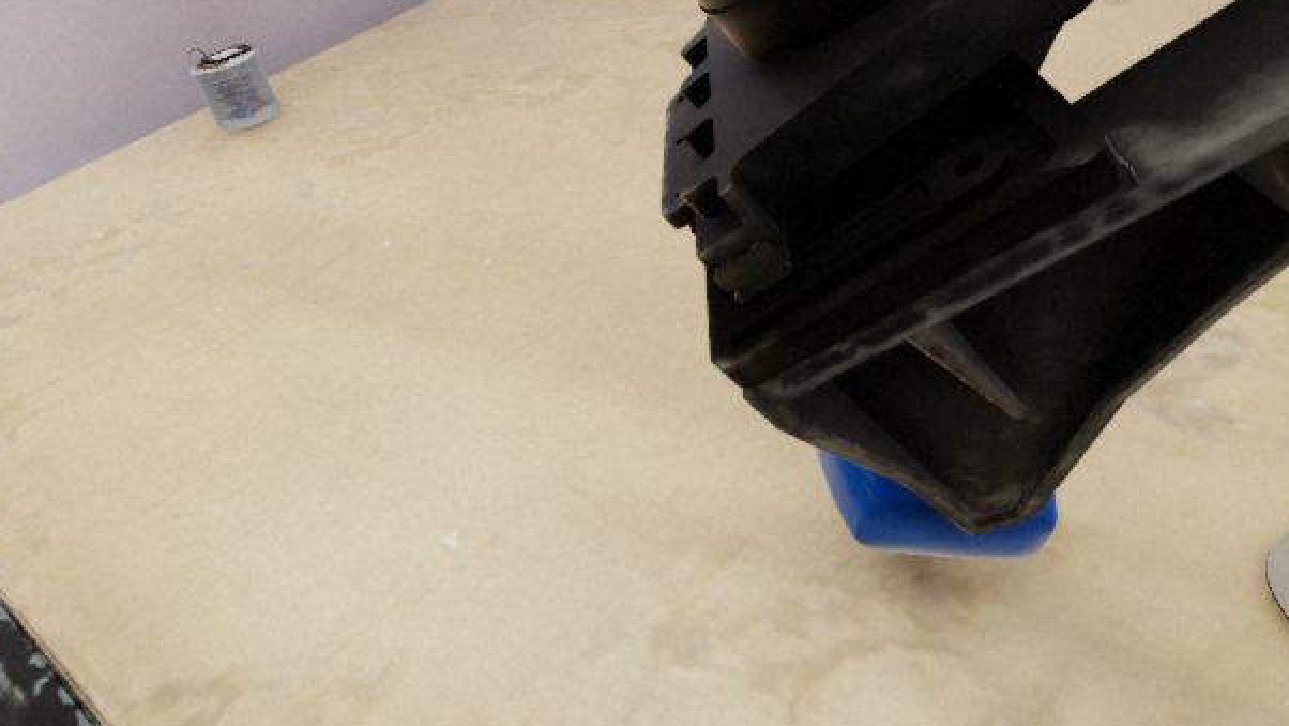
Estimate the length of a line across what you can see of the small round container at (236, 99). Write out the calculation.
True size ≈ 5.5 cm
Edges: (209, 109), (271, 89)
Apparent size = √((271 − 209)² + (109 − 89)²) = 65 px
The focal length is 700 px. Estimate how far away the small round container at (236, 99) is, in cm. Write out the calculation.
Distance from the camera = focal length × true size / apparent size = 700 × 5.5 / 65 = 59.2 cm
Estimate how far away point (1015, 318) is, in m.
0.11
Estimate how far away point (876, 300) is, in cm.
8.4
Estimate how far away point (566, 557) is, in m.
0.21
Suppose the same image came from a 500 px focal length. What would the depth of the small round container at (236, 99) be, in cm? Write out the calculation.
Distance from the camera = focal length × true size / apparent size = 500 × 5.5 / 65 = 42.3 cm
